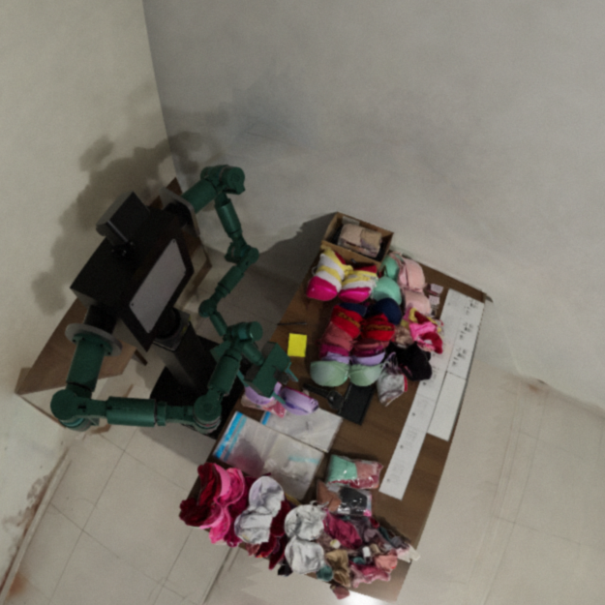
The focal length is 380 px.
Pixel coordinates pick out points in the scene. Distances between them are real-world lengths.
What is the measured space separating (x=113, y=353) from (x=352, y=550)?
1040 mm

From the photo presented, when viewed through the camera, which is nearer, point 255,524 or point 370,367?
point 255,524

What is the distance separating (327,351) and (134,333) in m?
0.792

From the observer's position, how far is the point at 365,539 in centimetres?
119.7

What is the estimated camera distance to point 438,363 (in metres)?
1.631

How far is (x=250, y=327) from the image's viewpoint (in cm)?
101.2

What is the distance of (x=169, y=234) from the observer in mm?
1021

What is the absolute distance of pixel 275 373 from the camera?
1169 millimetres

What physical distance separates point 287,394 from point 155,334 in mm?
476

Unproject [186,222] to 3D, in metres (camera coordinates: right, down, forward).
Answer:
(-0.360, -0.249, 1.134)

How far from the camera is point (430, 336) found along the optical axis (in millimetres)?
1580

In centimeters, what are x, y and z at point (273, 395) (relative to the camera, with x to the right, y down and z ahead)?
(-9.4, 29.4, 119.0)

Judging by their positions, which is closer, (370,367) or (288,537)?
(288,537)

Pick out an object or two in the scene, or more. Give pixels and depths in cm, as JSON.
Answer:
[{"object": "white bra", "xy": [271, 496], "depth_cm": 118.6}]

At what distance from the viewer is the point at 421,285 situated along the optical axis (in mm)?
1805

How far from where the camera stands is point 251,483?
1268mm

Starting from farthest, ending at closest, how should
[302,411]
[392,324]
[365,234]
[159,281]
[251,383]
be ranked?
[365,234] → [392,324] → [302,411] → [251,383] → [159,281]

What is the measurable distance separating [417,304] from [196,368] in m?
1.031
